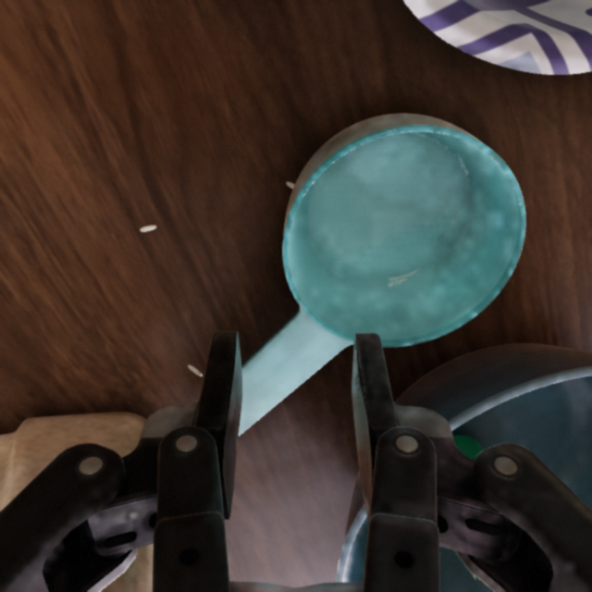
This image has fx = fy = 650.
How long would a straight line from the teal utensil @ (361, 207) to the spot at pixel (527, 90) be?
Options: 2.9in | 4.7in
2.9in
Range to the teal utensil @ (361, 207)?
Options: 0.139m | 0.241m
0.241m
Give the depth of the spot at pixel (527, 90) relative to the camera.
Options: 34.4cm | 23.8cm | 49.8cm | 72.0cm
23.8cm
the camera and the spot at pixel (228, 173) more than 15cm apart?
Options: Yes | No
Yes
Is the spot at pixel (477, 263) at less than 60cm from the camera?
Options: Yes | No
Yes
